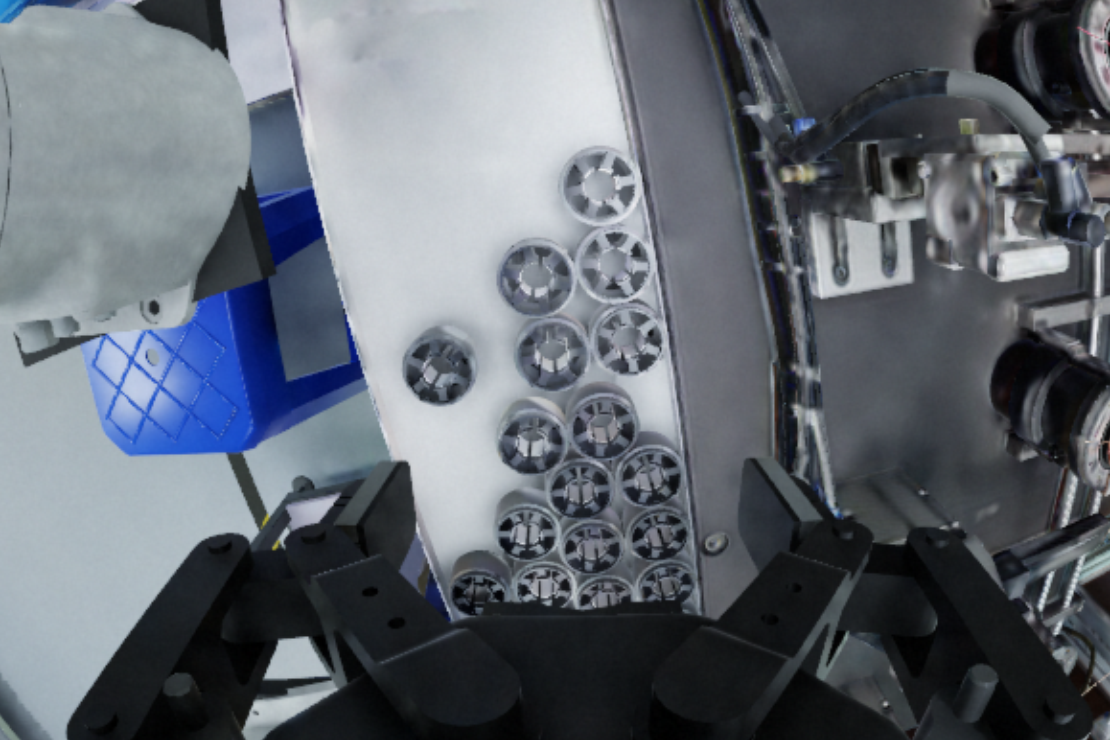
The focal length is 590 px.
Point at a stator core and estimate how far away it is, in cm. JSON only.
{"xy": [593, 474], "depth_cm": 29.3}
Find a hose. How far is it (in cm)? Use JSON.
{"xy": [892, 89], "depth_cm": 12.2}
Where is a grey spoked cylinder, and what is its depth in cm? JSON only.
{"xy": [610, 200], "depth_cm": 24.6}
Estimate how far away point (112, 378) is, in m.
0.658
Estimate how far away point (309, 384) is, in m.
0.823
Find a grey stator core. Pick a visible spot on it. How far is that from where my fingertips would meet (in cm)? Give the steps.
Where the fingertips would meet: pixel (577, 485), depth ≈ 15.5 cm
Grey stator core: pixel (512, 271), depth ≈ 25.8 cm
Forward = object depth - fingertip depth = 25.8 - 15.5 = 10.3 cm
Right of the fingertips ≈ -2.6 cm
Down from the fingertips ≈ -7.9 cm
Total distance = sqrt(forward^2 + right^2 + down^2) = sqrt(10.3^2 + (-2.6)^2 + (-7.9)^2) = 13.2 cm
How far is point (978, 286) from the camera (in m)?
0.268
